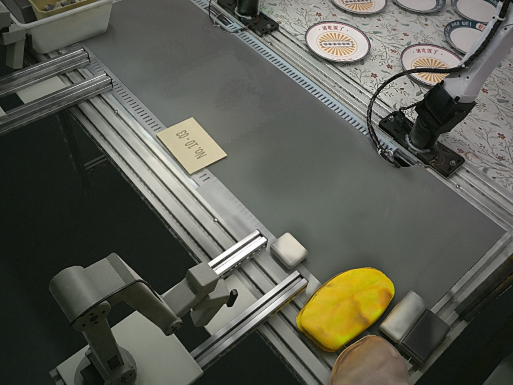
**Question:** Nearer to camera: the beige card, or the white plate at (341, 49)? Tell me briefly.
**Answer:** The beige card, by the look of it.

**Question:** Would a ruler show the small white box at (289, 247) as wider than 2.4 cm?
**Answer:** yes

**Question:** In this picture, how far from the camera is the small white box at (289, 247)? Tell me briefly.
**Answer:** Looks like 85.2 cm.

